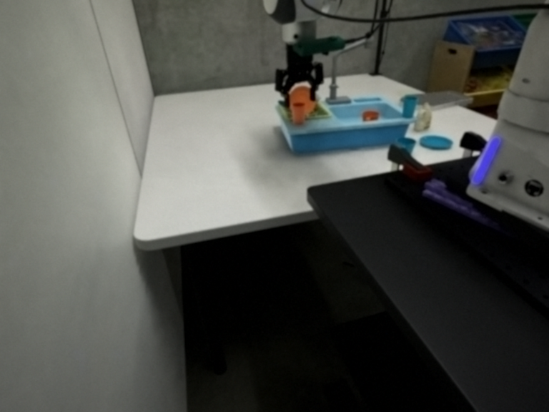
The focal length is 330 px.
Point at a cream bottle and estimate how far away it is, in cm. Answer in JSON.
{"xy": [419, 125], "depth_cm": 112.5}
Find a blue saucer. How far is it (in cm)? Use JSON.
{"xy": [437, 141], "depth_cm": 105.7}
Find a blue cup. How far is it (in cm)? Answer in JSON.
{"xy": [412, 104], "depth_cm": 97.6}
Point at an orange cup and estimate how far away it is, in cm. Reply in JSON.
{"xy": [299, 114], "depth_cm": 97.6}
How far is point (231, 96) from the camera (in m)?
1.632
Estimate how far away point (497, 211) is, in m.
0.471
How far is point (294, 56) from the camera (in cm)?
87.3
